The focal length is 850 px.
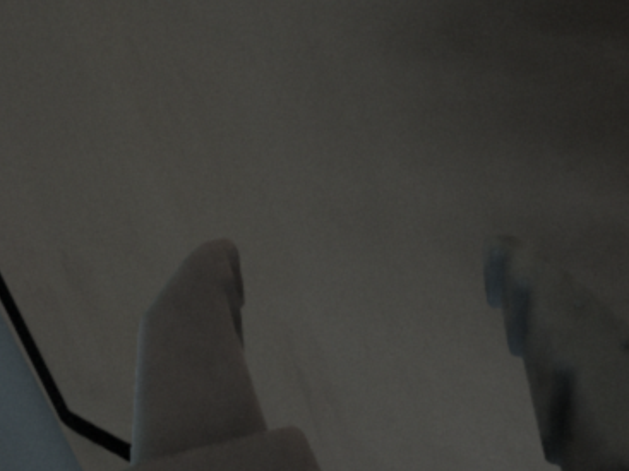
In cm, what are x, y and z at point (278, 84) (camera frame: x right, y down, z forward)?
(-1.0, -4.1, 22.9)

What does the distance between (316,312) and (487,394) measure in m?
0.063

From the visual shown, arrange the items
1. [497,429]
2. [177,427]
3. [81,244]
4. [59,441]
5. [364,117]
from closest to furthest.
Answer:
[177,427]
[364,117]
[497,429]
[81,244]
[59,441]

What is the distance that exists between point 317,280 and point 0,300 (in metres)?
0.263

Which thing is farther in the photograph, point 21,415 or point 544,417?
point 21,415

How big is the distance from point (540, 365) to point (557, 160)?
3.20 inches

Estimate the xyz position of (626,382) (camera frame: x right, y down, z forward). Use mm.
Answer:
(36, 17, 97)

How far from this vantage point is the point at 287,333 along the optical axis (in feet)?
0.952

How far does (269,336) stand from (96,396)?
0.586ft

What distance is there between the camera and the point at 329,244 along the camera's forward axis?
0.249m

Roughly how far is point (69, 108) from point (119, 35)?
55mm

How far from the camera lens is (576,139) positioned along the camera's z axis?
0.175 meters

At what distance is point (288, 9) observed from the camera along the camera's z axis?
212mm

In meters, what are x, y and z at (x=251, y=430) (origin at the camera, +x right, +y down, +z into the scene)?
(-0.007, 0.021, 0.092)

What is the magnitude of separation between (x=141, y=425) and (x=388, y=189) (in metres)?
0.136

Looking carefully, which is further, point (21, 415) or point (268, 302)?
point (21, 415)

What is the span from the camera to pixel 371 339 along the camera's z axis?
0.260 meters

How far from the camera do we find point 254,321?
300 millimetres

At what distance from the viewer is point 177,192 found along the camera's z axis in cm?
29.1

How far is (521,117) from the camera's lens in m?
0.182

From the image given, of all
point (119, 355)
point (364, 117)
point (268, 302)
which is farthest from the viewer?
point (119, 355)

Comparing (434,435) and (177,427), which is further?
(434,435)

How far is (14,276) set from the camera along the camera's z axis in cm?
43.4
